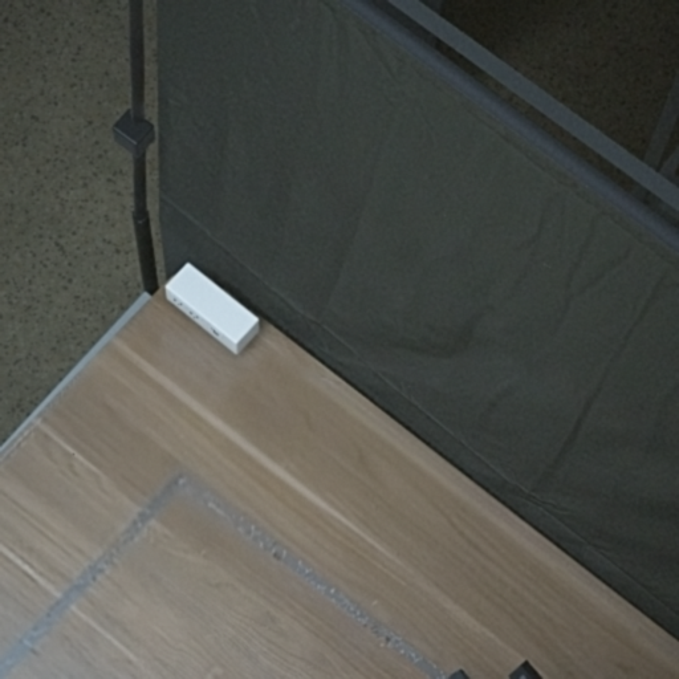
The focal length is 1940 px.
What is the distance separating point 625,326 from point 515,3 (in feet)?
6.533

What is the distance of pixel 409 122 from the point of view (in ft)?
7.080

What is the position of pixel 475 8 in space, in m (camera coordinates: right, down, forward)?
(0.281, -0.684, 4.020)

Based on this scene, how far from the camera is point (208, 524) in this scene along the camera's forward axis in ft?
8.846

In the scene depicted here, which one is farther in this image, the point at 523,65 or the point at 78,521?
the point at 523,65

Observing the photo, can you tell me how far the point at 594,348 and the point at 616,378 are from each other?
0.048 m

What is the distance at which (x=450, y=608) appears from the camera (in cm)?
266.4

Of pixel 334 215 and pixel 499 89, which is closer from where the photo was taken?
pixel 334 215

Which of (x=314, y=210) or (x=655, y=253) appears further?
(x=314, y=210)

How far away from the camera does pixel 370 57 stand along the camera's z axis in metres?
2.113

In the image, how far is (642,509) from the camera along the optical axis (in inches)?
96.91

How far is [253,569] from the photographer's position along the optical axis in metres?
2.675

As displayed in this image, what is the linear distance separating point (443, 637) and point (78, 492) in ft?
1.782

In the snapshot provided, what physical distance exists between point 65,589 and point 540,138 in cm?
102.9

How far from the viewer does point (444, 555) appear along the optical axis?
2691 mm

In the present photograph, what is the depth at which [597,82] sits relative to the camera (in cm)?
396.5

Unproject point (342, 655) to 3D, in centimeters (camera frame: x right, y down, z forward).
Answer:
(0.4, 42.8, 263.5)
